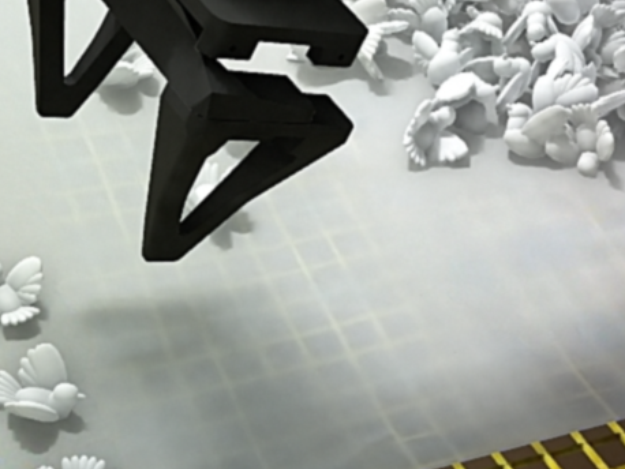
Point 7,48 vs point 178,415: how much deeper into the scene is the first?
13.5 cm farther.
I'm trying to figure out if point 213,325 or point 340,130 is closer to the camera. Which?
Point 340,130.
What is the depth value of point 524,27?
The depth is 80.4 cm.
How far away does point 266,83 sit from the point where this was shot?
56.0 cm from the camera.
